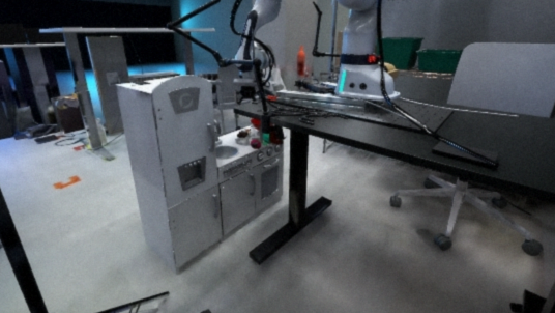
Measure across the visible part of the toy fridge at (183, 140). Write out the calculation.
Actual span ~ 22.8 cm
Opposite edges: (158, 144), (215, 136)
Apparent span = sqrt((215 - 158)**2 + (144 - 136)**2) = 58 px
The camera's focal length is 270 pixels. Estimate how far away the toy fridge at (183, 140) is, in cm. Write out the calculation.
Depth = focal length * actual span / apparent span = 270 * 22.8 / 58 = 106.1 cm
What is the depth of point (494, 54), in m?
1.52
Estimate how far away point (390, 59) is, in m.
1.91
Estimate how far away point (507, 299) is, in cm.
107.0
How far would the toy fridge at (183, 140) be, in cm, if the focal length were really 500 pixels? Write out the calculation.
Depth = focal length * actual span / apparent span = 500 * 22.8 / 58 = 196.6 cm
